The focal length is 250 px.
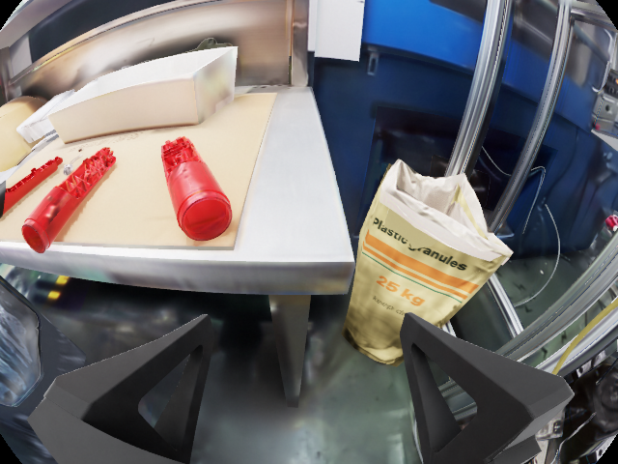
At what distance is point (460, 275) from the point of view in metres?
0.546

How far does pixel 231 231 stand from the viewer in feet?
0.522

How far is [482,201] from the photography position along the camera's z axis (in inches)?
46.39

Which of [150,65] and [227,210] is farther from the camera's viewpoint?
[150,65]

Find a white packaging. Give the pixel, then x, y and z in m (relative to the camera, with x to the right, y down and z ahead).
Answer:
(49, 105), at (-0.686, -0.334, 0.356)

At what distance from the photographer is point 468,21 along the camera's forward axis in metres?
0.436

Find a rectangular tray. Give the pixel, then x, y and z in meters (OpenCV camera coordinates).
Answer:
(166, 92), at (-0.192, -0.189, 0.270)

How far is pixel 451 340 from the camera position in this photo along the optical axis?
70 mm

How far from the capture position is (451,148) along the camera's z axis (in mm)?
1046

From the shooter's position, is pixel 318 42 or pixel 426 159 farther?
pixel 426 159

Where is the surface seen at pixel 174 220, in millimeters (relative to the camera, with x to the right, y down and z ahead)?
(-97, -8, 165)

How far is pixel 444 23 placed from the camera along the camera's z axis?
45.3 centimetres

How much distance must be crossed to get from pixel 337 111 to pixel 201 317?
70.4 cm

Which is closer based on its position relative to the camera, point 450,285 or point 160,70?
point 160,70

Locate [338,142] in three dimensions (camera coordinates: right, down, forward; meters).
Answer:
(0.091, -0.275, 0.746)

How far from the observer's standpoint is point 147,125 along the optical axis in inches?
12.25

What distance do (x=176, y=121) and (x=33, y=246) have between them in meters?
0.257

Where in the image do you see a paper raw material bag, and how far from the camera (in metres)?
(437, 253), 0.546 metres

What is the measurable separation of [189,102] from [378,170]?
971mm

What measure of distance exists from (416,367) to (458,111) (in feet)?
2.815
